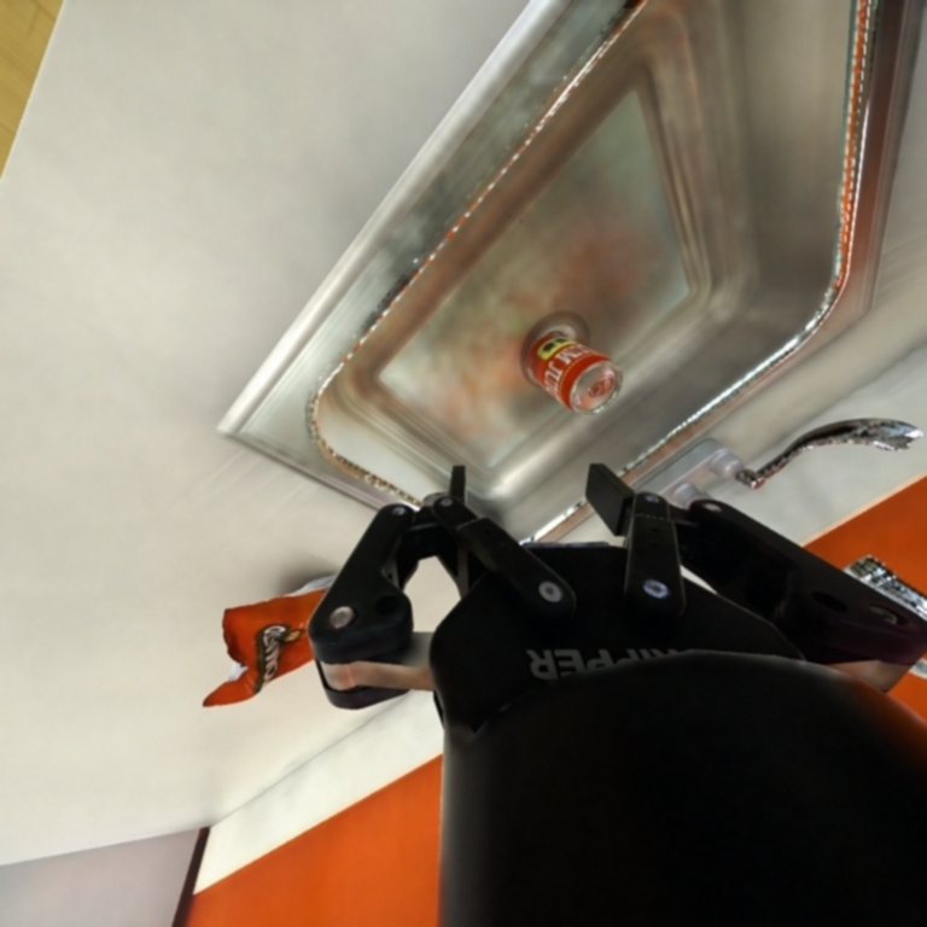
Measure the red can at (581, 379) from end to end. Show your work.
Physical size ≈ 10.8 cm
Edge pixels: (528, 353), (616, 397)
Apparent size = sqrt((616 - 528)^2 + (397 - 353)^2) = 98 px
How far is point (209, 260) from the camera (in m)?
0.157
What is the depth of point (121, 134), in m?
0.128
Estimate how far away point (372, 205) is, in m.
0.161
